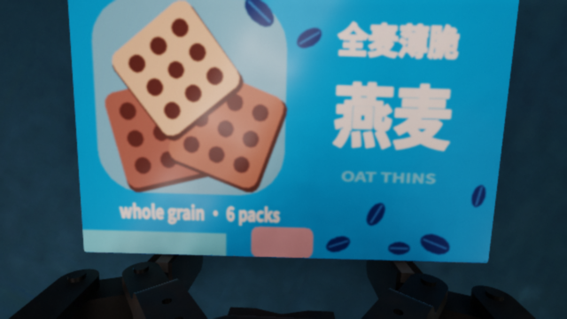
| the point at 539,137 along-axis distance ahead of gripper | 0.02 meters. |
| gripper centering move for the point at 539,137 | 0.15 meters to the right, 0.06 meters up. |
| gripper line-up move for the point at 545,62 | 0.15 meters to the right, 0.10 meters up. |
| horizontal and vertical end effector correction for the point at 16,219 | 0.16 meters to the left, 0.01 meters up. |
